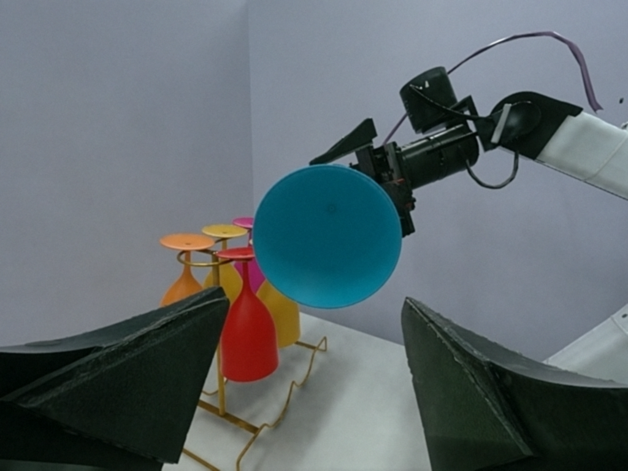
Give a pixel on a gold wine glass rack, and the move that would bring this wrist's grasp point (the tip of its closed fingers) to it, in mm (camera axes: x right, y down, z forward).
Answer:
(222, 406), offset (-150, 257, 339)

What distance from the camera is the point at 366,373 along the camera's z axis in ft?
2.15

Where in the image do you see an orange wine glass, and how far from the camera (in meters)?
(192, 240), 0.446 meters

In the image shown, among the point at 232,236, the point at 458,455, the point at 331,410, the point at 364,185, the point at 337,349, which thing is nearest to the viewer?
the point at 458,455

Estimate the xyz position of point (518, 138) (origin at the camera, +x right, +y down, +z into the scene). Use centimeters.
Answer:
(21.8, -10.3, 30.8)

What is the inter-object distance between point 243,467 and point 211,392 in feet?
0.59

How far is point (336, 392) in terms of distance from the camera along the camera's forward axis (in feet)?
1.96

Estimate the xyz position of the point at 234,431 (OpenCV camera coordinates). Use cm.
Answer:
(-14.0, 34.4, 50.9)

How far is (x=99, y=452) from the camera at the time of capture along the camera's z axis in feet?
0.24

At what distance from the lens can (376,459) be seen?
0.47 metres

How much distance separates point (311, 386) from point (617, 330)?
49.8cm

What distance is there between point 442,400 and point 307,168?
0.11m

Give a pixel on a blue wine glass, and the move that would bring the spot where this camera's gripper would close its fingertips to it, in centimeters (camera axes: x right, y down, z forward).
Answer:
[325,221], offset (1.2, -3.7, 11.8)

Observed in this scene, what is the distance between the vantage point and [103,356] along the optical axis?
6.8 centimetres

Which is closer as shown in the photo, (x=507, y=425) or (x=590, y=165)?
(x=507, y=425)

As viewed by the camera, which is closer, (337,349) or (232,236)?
(232,236)

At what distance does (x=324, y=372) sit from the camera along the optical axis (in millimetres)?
654

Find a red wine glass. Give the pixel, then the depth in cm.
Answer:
[250, 358], 37.5 cm

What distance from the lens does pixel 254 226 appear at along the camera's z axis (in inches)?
6.32

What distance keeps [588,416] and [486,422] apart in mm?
26

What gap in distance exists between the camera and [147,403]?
85 mm
